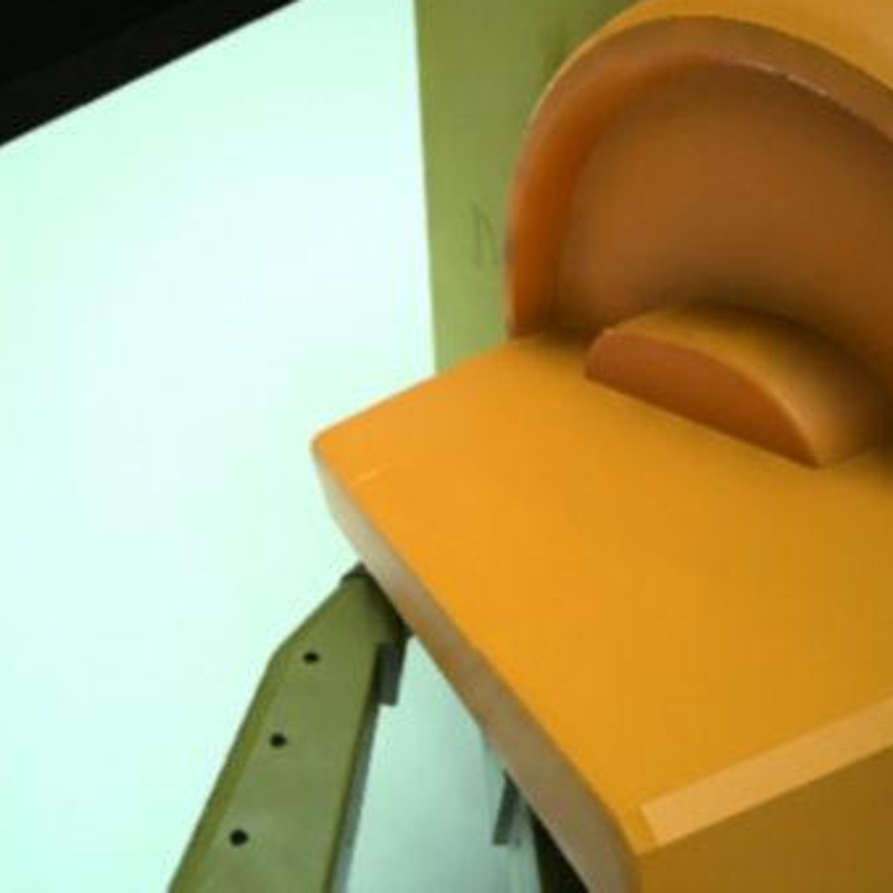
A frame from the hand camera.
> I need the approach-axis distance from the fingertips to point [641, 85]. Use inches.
roughly 0.3 in
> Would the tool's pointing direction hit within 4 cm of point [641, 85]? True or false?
false
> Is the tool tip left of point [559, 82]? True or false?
true
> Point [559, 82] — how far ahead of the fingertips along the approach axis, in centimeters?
roughly 1.3 cm
